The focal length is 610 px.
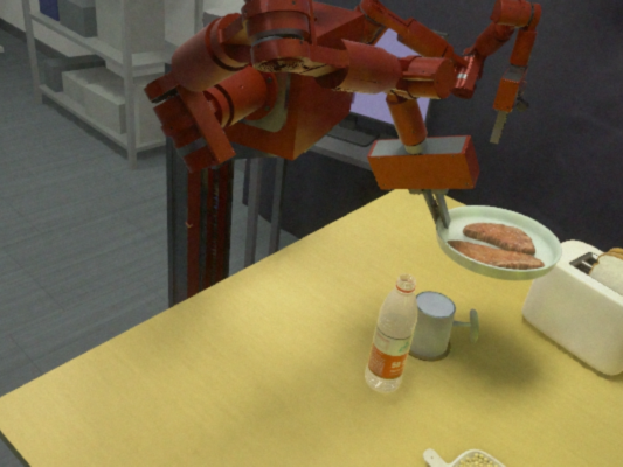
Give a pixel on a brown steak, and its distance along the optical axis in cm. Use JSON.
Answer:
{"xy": [505, 237], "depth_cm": 104.2}

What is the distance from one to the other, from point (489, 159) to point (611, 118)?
0.403m

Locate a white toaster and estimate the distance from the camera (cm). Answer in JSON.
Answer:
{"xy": [602, 325], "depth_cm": 109.2}

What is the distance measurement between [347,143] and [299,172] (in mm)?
627

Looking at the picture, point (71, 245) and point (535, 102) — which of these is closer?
point (535, 102)

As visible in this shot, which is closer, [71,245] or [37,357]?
[37,357]

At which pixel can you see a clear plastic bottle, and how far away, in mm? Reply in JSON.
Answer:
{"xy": [380, 359], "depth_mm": 998}

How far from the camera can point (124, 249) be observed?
8.407ft

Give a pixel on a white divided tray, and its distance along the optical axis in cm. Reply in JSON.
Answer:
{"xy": [438, 461], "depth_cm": 90.4}

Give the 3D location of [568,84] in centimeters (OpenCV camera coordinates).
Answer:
(72.4, -42.0, 170.7)

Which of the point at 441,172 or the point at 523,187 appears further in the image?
the point at 523,187

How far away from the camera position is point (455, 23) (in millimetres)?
1878

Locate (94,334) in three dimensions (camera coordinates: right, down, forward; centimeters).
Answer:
(-74.8, 34.8, 213.0)

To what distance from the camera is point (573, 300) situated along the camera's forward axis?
112.7 cm

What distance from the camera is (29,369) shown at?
196.9 centimetres

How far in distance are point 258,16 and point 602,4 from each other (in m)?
1.303

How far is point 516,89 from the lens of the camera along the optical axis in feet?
4.594

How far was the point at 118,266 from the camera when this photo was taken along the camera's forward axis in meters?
2.460

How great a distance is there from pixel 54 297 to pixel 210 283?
933 millimetres

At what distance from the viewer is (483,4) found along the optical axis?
5.906 feet

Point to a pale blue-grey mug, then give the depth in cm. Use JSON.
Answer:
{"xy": [433, 313], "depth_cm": 116.5}

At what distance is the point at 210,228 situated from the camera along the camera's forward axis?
1.543m
